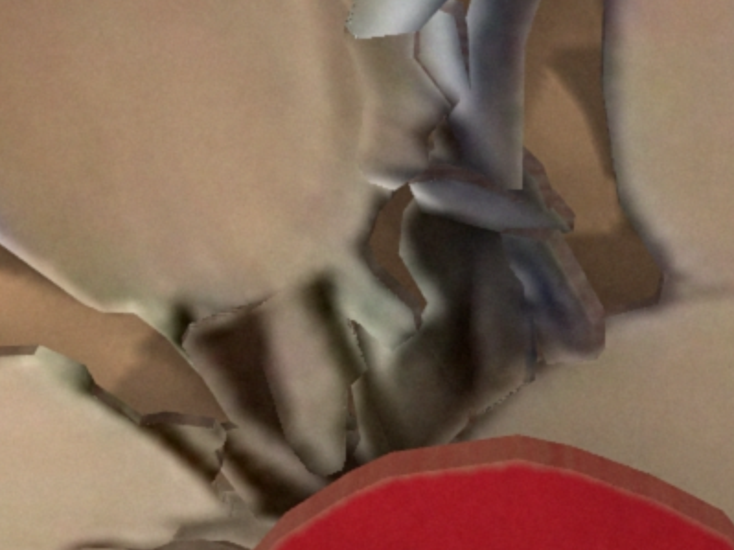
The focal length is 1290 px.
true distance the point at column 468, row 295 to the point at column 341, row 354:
1.6 cm
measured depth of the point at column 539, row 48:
14.0 cm
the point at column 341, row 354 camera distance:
14.7 cm
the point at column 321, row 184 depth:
13.8 cm
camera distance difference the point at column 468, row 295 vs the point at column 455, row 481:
4.2 cm
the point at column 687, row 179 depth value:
14.0 cm
